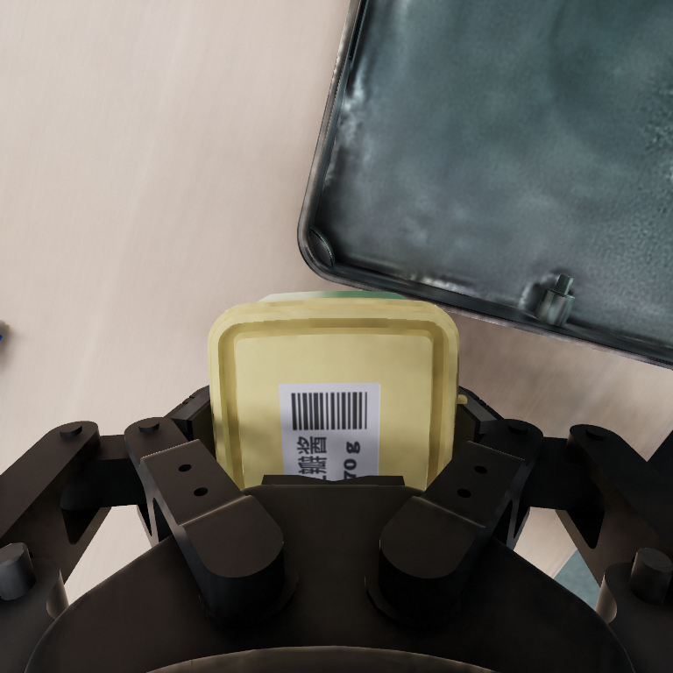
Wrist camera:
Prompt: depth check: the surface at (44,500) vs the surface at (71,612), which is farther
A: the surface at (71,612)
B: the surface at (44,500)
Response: B

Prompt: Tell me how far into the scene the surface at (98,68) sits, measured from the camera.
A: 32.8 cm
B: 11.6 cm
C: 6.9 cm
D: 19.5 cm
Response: D

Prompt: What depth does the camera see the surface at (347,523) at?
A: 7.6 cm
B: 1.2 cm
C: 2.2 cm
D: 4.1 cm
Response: A

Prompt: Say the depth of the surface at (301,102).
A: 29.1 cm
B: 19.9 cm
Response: B

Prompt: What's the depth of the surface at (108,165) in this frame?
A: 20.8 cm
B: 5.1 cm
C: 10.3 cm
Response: A

